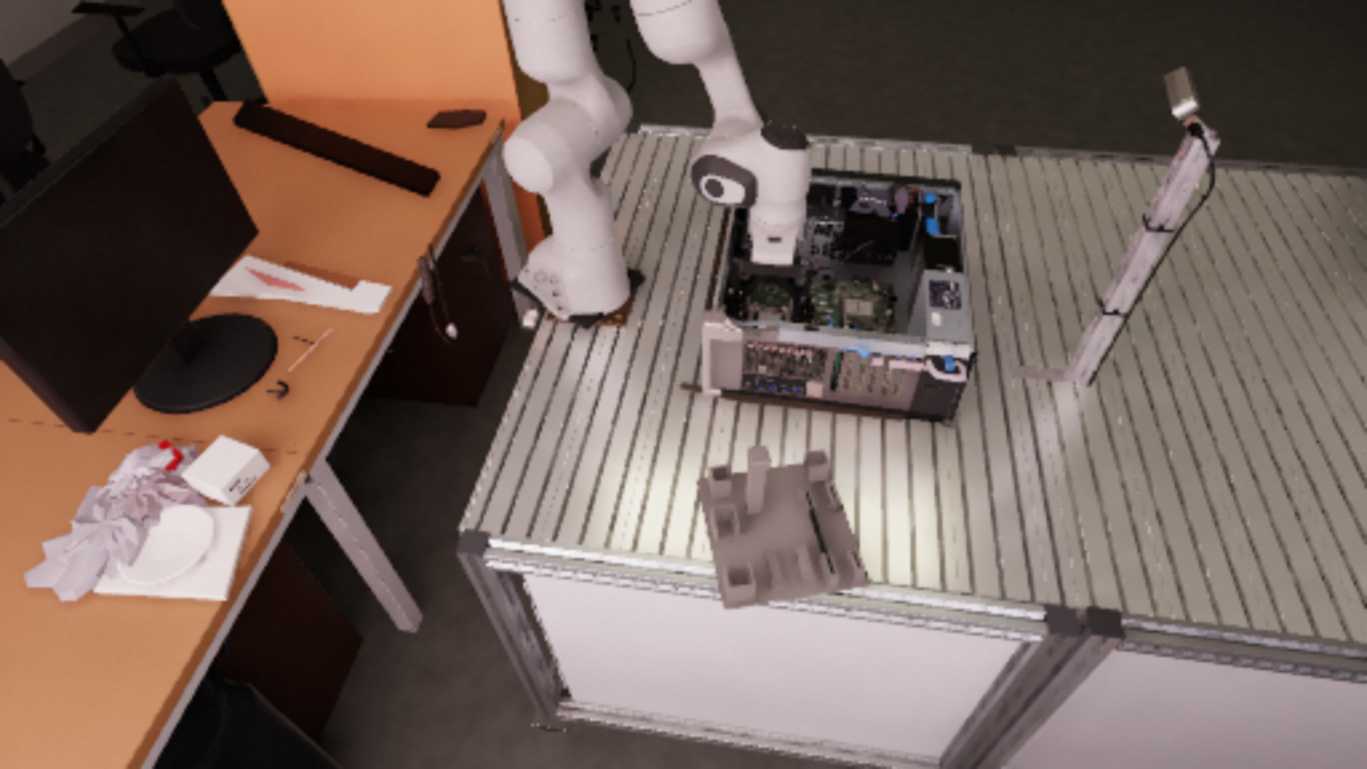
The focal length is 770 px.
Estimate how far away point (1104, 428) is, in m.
1.25
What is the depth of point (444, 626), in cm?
191.9
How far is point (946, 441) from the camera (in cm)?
124.4
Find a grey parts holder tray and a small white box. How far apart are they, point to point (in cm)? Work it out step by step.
Grey parts holder tray: at (786, 546), depth ≈ 112.2 cm
Small white box: at (212, 473), depth ≈ 127.9 cm
Offset in the image plane ≈ 93.2 cm
Depth offset = 127.9 − 112.2 = 15.7 cm
Straight-line distance = √(offset in the image plane² + depth offset²) = √(93.2² + 15.7²) = 94.5 cm
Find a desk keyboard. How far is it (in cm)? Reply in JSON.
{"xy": [260, 121], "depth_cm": 209.3}
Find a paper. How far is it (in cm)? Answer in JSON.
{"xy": [249, 279], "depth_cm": 167.0}
